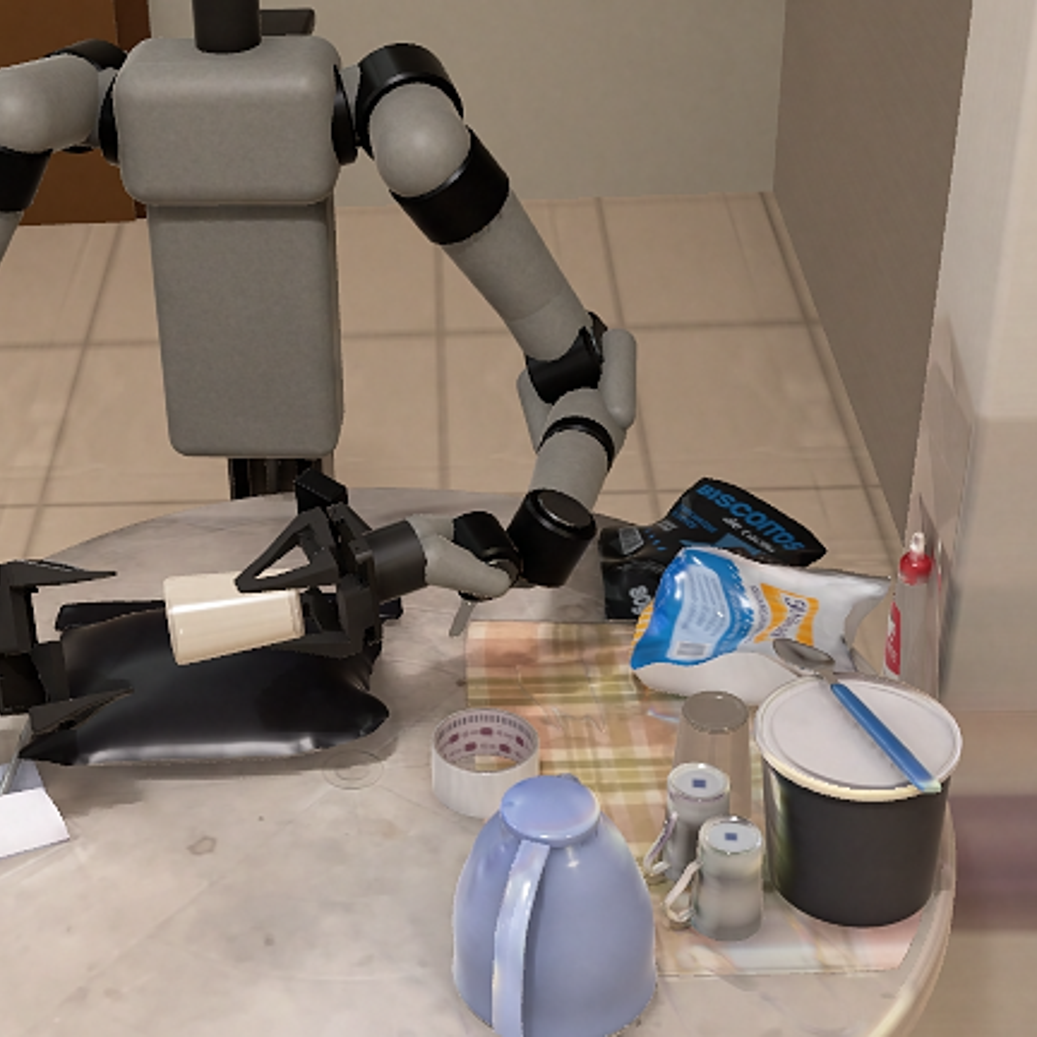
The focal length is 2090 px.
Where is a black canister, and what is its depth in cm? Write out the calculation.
Pixel: (824, 860)
Opposite edges: (766, 836), (938, 856)
Span in pixels = √((938 - 766)² + (856 - 836)²) = 173 px
Real span ≈ 12.4 cm
Distance from the camera = focal length · real span / span in pixels = 2090 · 12.4 / 173 = 149.8 cm
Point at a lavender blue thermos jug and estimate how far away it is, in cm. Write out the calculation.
Pixel: (558, 961)
Opposite edges: (453, 922), (654, 922)
Span in pixels = 654 - 453 = 201 px
Real span ≈ 14.2 cm
Distance from the camera = focal length · real span / span in pixels = 2090 · 14.2 / 201 = 147.7 cm
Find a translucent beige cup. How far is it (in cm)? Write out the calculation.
Pixel: (193, 603)
Opposite edges: (168, 622), (299, 603)
Span in pixels = √((299 - 168)² + (622 - 603)²) = 132 px
Real span ≈ 10.1 cm
Distance from the camera = focal length · real span / span in pixels = 2090 · 10.1 / 132 = 159.9 cm
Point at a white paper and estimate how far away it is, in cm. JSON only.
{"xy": [10, 834], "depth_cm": 170.6}
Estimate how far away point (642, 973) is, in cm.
148.8
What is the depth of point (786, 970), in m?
1.54
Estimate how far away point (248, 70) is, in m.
1.82
